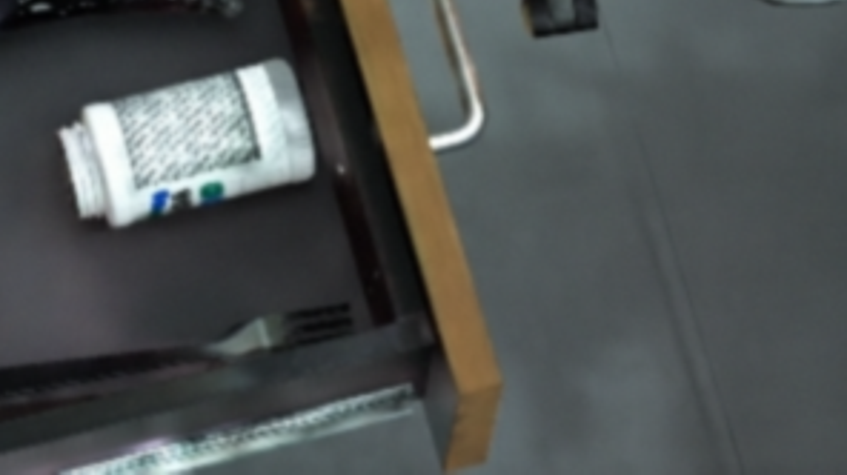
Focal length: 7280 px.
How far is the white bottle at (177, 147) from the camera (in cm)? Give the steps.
Physical size ≈ 10.6 cm
Edges: (63, 176), (306, 115)
Size in pixels = √((306 - 63)² + (176 - 115)²) = 251 px
Distance from the camera = focal length × physical size / size in pixels = 7280 × 10.6 / 251 = 307.4 cm
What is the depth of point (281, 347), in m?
3.085
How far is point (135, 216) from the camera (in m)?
3.078
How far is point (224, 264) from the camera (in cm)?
310.1
